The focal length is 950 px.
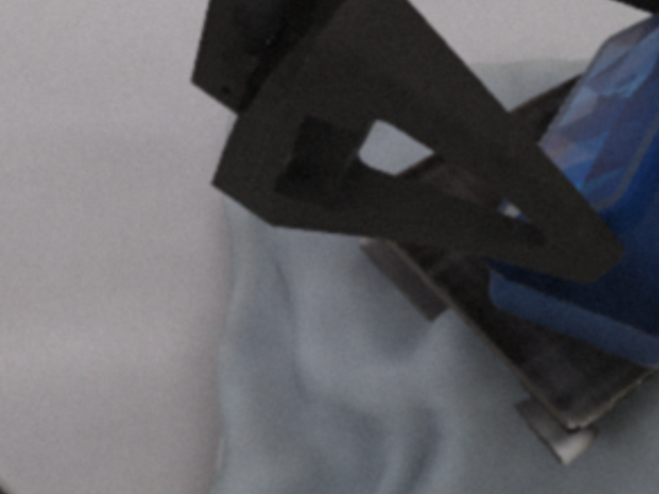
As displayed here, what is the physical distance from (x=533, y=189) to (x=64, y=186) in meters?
0.195

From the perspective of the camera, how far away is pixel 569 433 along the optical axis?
234 millimetres

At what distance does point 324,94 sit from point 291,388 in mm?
100

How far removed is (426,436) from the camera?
24.3 cm

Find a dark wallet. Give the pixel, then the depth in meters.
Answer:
[574, 402], 0.221 meters

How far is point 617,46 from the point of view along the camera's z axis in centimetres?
26.1

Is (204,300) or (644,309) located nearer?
(644,309)

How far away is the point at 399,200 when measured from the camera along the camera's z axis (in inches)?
8.35

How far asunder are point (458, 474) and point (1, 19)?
277mm

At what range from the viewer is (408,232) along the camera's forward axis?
8.35 inches

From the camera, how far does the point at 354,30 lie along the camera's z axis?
167 millimetres

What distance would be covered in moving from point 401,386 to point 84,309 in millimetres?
110

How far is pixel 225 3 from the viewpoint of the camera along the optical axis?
0.201m

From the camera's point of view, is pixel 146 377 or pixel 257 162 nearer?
pixel 257 162

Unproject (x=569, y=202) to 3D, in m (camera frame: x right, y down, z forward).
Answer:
(0.048, -0.009, 0.189)

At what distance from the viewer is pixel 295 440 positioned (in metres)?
0.240

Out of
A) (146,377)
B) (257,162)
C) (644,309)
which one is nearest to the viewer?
(257,162)

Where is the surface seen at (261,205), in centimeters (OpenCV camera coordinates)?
(-1.5, -0.9, 21.4)
